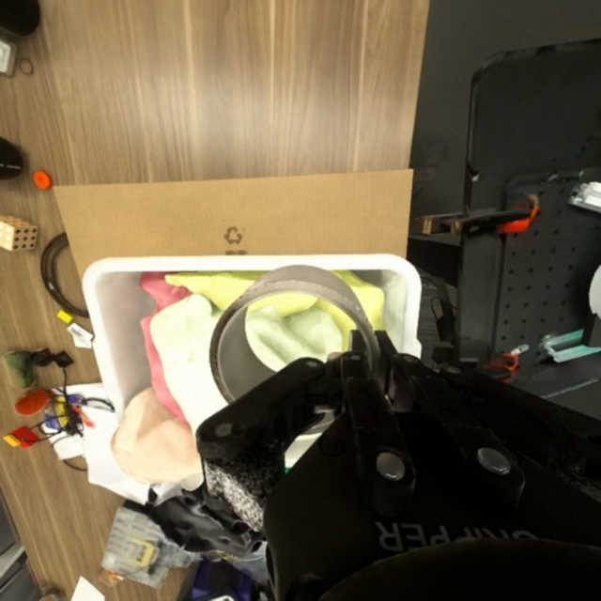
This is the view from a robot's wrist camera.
[request] What's the distance to the grey tape roll at <231, 375> from the camera position? Give it in mm. Digits only.
[reply] 155
[request] Give an estimate of the distance between the grey tape roll at <231, 375> and pixel <133, 488>. Give it in mm. Digits only.
[reply] 920
[request] Not the pixel distance, the real one: how far is the sorting case at <151, 556> from pixel <25, 80>? Give it in mm. Digits only.
[reply] 1271
